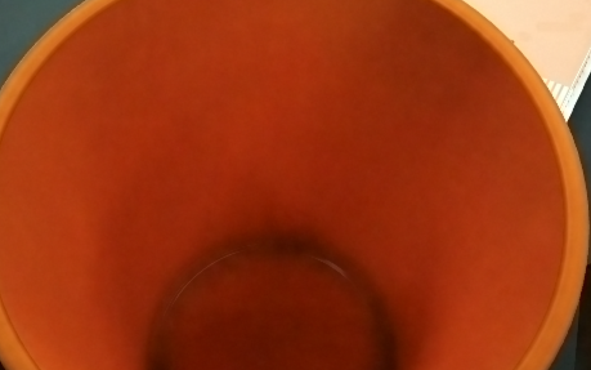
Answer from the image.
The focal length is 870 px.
Between pixel [5, 65] and pixel [356, 346], the nearer to the camera turns out to be pixel [356, 346].
The actual distance between the orange cup at pixel [390, 194] and pixel [5, 65] is close to 30.3 centimetres.
Of pixel [563, 62] and the orange cup at pixel [390, 194], the camera is farther from pixel [563, 62].
Pixel [276, 200] appears at a camera distance of 17.9 centimetres.
